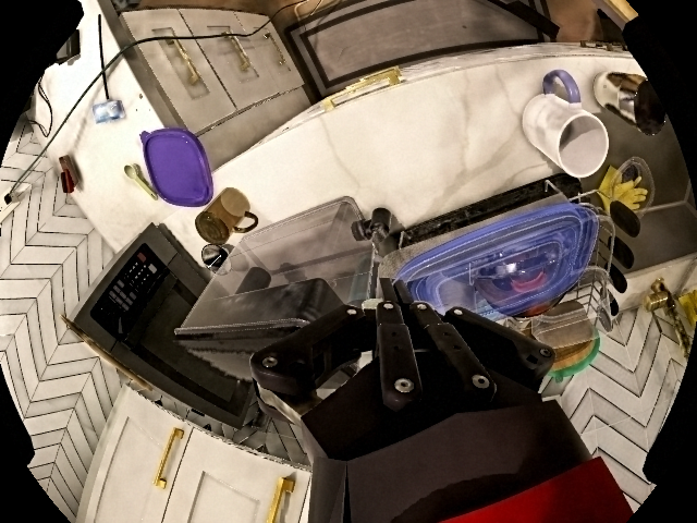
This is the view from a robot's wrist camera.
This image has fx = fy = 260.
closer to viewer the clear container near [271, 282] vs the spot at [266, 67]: the clear container near [271, 282]
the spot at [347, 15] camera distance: 77.9 centimetres
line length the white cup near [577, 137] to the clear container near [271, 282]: 44.5 centimetres
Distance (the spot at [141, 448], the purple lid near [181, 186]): 66.0 centimetres
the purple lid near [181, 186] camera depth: 44.2 centimetres
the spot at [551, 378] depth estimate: 46.0 centimetres
